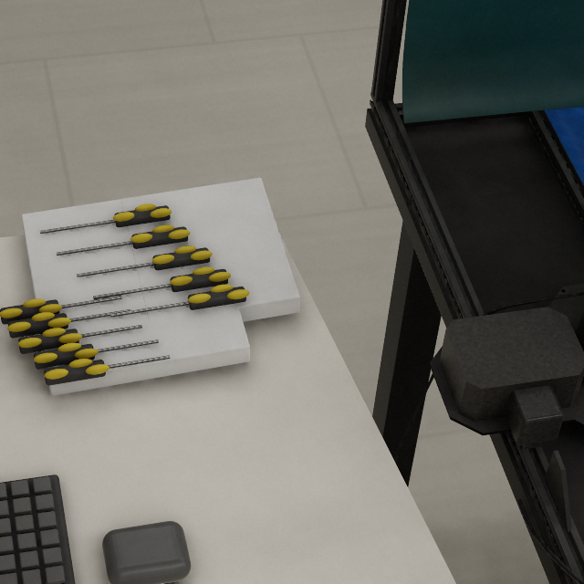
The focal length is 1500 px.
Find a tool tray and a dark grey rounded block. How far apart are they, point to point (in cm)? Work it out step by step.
Tool tray: pixel (207, 333), depth ≈ 140.9 cm
Dark grey rounded block: pixel (161, 553), depth ≈ 124.7 cm
Gap across the image ≈ 18.0 cm
Depth gap = 140.9 - 124.7 = 16.2 cm
Total distance = √(gap across the image² + depth gap²) = √(18.0² + 16.2²) = 24.2 cm
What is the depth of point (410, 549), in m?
1.295
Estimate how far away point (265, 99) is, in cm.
281.0
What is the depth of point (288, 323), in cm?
146.6
